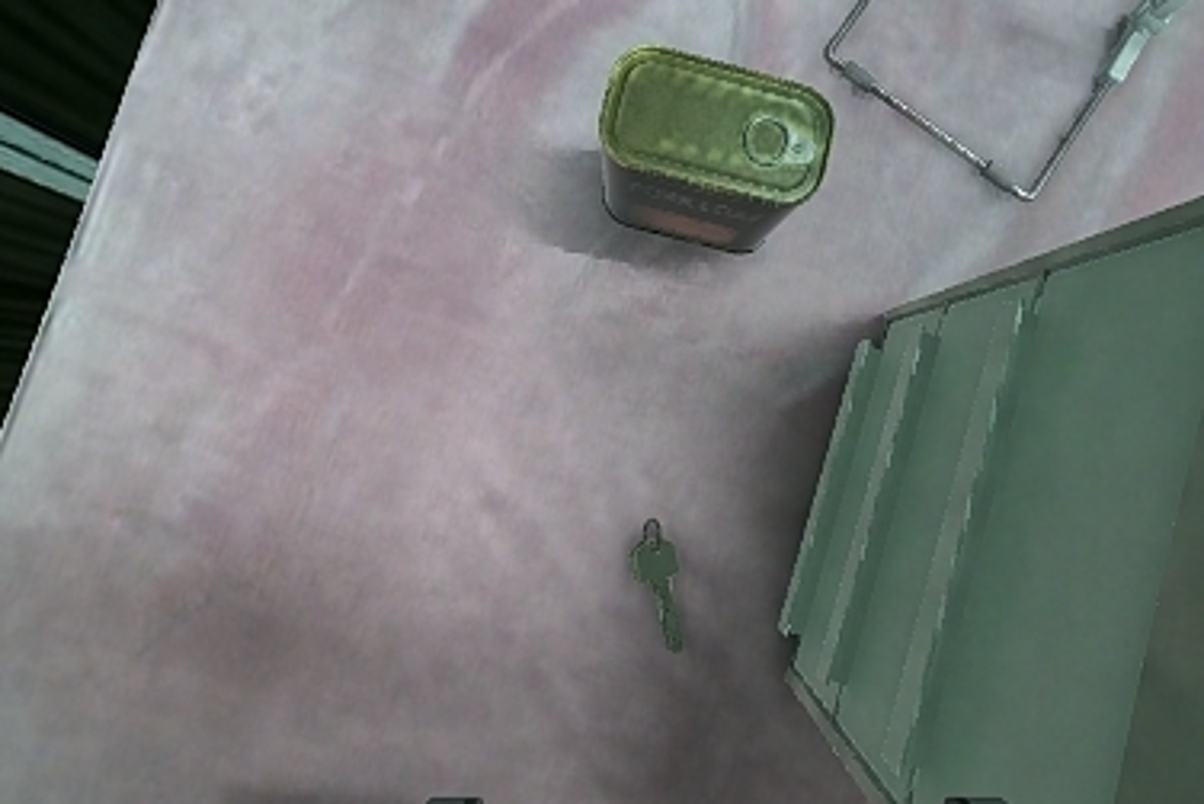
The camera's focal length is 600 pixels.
Question: The meat can — how wide is it in reality?
Answer: 97 mm.

Question: I'm trying to tell which is farther from the camera, the keys or the meat can.
Answer: The keys.

